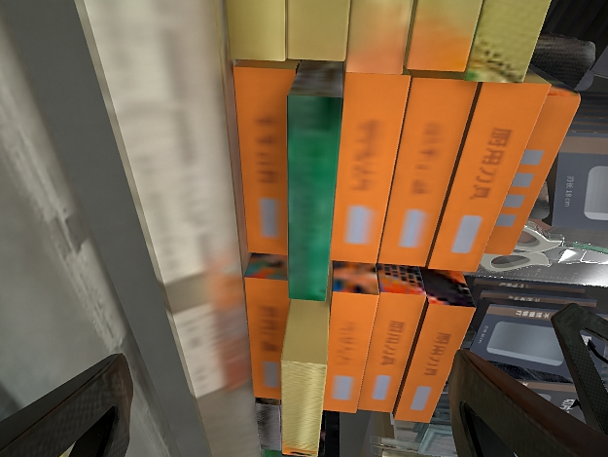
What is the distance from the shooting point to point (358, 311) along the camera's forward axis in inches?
9.00

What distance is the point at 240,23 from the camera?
0.507 feet

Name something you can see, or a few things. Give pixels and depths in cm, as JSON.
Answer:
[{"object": "yellow box", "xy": [506, 61], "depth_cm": 15.5}, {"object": "boxed knife", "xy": [310, 234], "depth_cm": 17.4}]

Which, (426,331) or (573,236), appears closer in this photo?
(426,331)

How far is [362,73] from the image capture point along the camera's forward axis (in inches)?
6.43

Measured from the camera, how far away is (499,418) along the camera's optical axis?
7.3cm

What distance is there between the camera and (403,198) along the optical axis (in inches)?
7.89

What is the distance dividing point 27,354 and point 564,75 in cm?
46.3

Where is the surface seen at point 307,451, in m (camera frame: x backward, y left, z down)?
(-0.256, -0.003, 0.157)

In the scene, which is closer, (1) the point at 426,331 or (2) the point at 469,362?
(2) the point at 469,362

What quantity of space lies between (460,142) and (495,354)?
18.80 inches

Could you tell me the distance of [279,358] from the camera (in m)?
0.267

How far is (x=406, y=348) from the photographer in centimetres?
25.0

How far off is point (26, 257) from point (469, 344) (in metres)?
0.550

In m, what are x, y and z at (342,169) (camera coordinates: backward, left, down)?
(-0.191, -0.021, -0.031)

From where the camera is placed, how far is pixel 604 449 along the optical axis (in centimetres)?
5.6

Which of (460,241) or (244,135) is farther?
(460,241)

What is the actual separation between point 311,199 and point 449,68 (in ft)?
0.269
